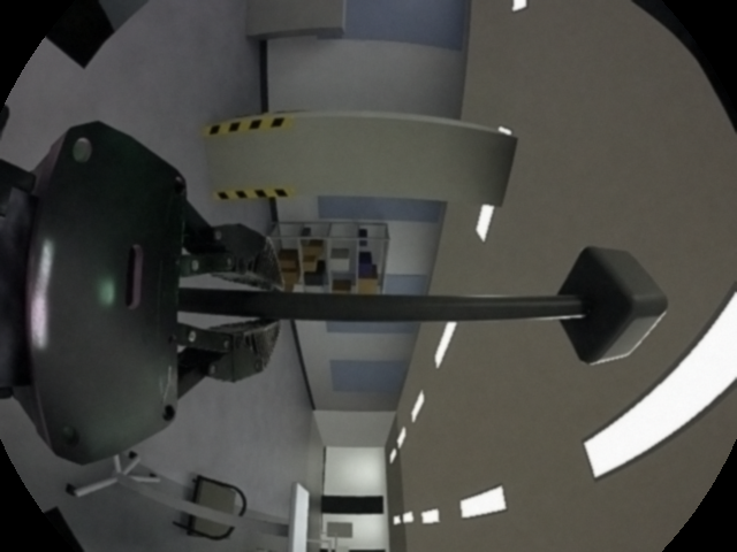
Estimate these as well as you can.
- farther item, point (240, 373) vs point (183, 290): Point (183, 290)
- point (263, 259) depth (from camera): 6.1 inches
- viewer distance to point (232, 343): 4.7 inches
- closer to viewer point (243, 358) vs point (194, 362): Point (194, 362)
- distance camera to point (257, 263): 5.9 inches
